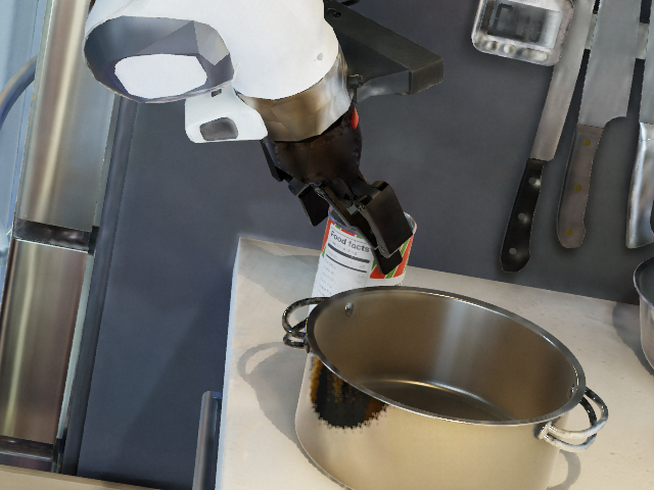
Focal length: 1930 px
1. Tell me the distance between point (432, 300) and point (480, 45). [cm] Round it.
26 cm.
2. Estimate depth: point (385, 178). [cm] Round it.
178 cm.
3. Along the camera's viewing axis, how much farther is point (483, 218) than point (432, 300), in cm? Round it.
23 cm.
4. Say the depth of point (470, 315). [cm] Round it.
156 cm.
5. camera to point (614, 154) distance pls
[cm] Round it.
177 cm.
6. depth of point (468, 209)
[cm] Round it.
179 cm.
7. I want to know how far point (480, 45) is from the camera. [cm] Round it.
168 cm.
